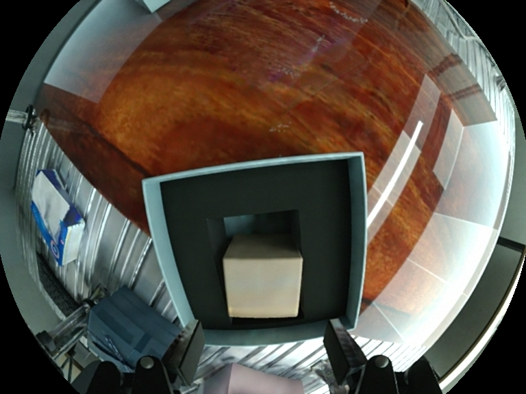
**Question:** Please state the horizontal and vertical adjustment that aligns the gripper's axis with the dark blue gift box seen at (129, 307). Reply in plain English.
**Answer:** Move 0.176 m left and 0.075 m down.

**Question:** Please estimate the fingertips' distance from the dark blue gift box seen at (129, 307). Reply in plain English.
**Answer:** I'd put it at 0.203 m.

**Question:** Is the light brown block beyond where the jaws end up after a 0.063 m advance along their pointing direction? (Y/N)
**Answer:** N

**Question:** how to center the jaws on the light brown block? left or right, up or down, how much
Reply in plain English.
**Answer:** That's 0.009 m left and 0.003 m up.

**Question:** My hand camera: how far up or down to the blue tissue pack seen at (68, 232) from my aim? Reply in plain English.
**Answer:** Jog 0.024 m up.

